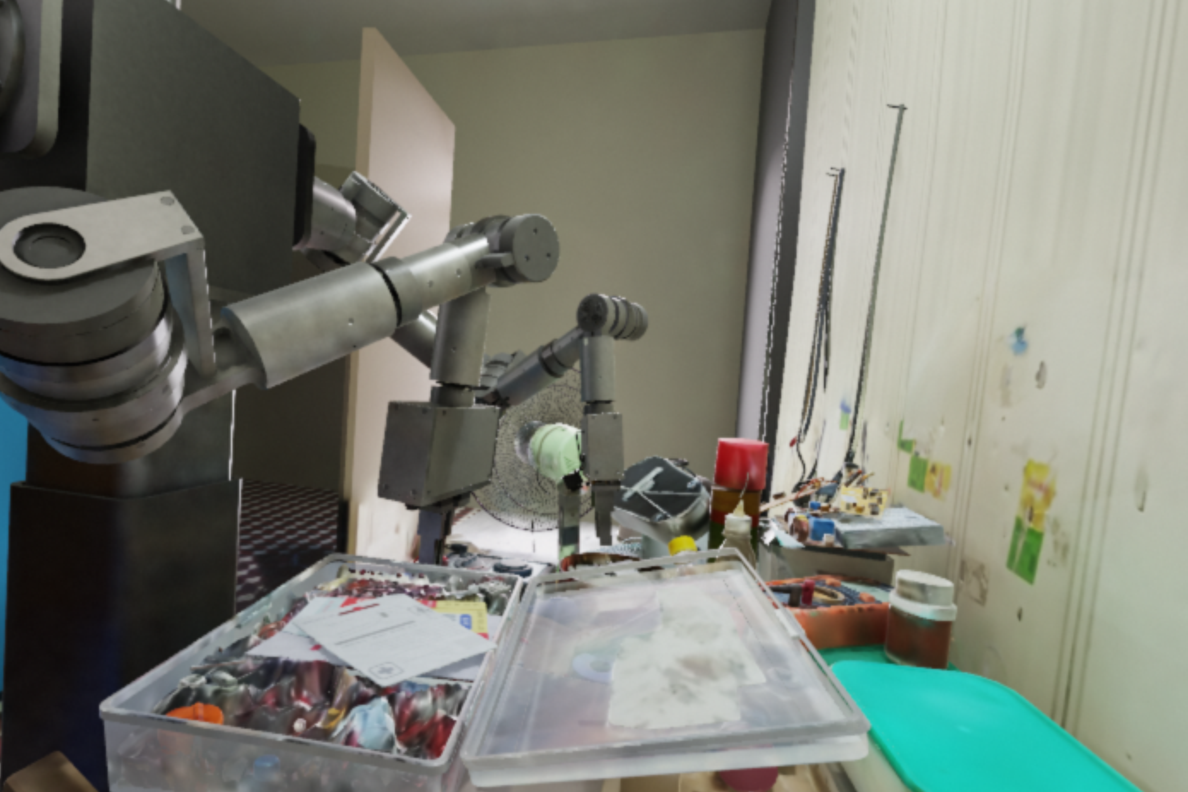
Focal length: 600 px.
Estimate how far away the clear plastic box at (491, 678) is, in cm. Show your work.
Actual size ≈ 35.8 cm
Edge pixels: (129, 683), (834, 674)
Size in the image = √((834 − 129)² + (683 − 674)²) = 705 px
Distance = focal length × actual size ÷ size in the image = 600 × 35.8 ÷ 705 = 30.5 cm
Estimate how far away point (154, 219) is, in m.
0.27
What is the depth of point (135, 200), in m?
0.27
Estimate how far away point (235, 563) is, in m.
0.70
